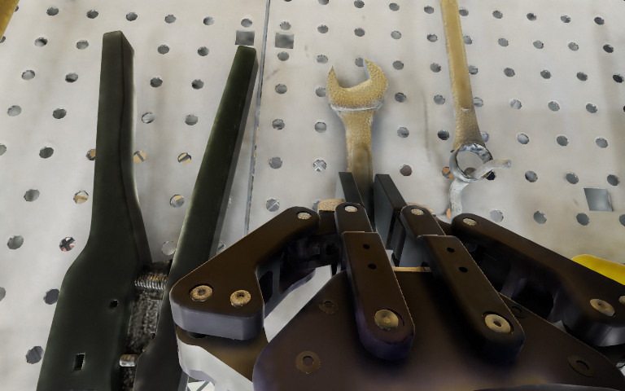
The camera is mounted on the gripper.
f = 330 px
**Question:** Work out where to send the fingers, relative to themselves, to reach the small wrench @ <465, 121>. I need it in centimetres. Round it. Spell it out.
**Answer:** Right by six centimetres, then up by three centimetres, then forward by two centimetres.

